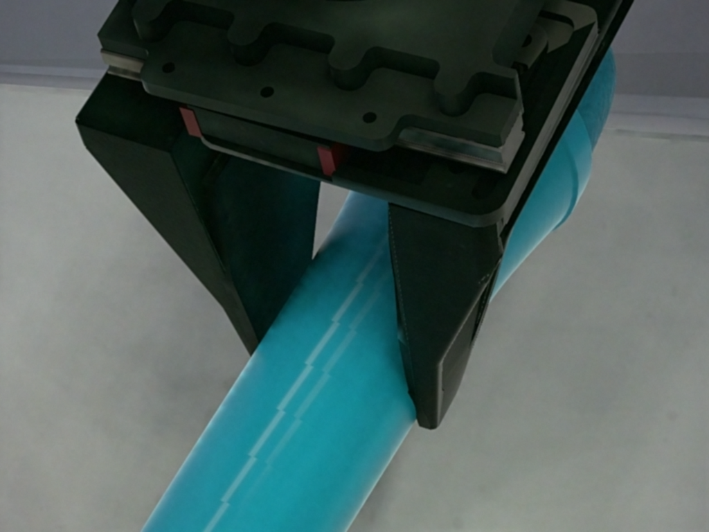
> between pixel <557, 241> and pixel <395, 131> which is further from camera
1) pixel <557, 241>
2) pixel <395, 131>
1
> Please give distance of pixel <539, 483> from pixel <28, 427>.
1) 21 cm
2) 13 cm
2
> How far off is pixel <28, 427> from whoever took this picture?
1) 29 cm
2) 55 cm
2
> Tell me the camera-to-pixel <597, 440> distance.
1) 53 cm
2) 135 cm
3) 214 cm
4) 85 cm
1
